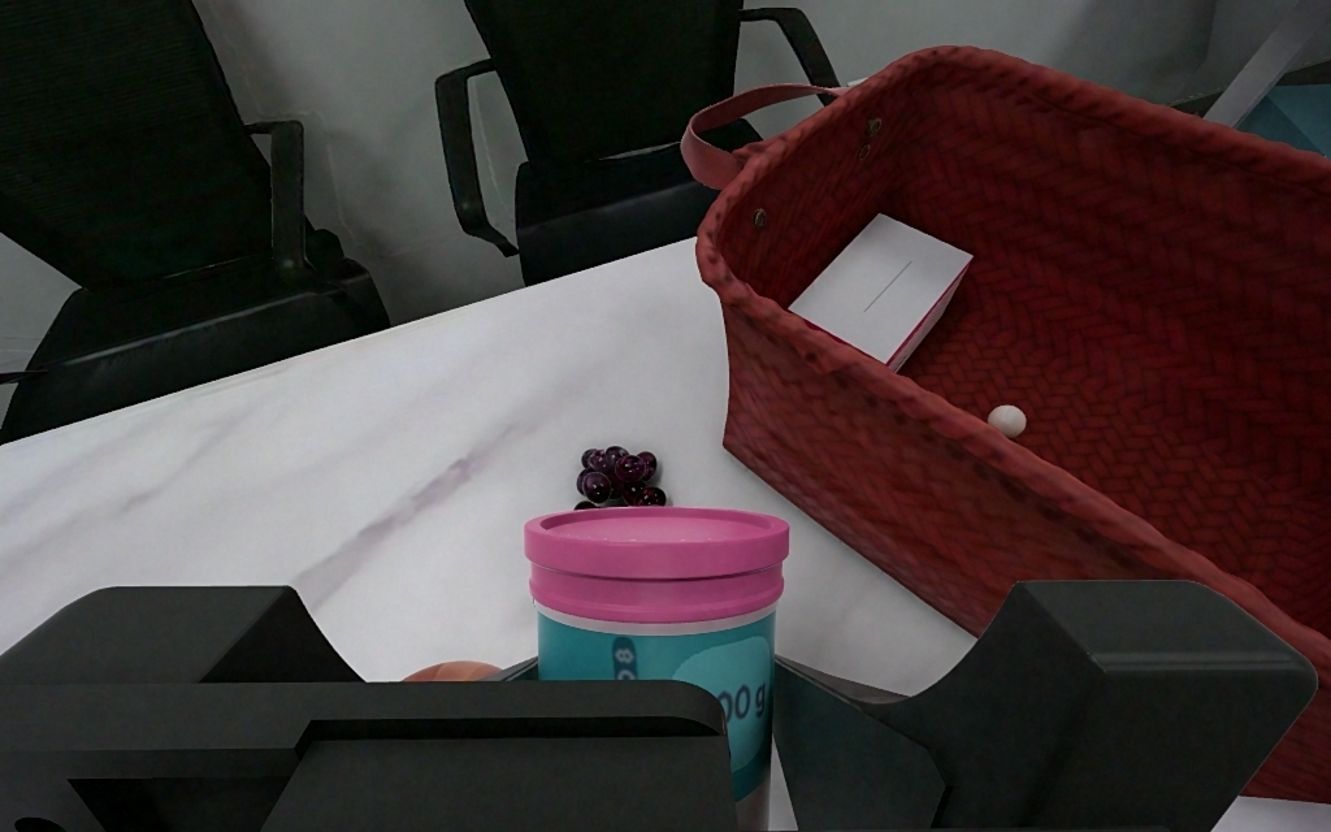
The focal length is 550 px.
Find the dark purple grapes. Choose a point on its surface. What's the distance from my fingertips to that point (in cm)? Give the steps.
Where the fingertips would meet: at (652, 668), depth: about 15.4 cm
Dark purple grapes: at (607, 466), depth: about 37.5 cm
Ahead = object depth - fingertip depth = 37.5 - 15.4 = 22.1 cm
Right of the fingertips: about -3.6 cm
Down from the fingertips: about -3.7 cm
Distance = sqrt(ahead^2 + right^2 + down^2) = sqrt(22.1^2 + (-3.6)^2 + (-3.7)^2) = 22.7 cm
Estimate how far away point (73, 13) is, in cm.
67.3
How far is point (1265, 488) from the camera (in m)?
0.355
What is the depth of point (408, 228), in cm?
117.3
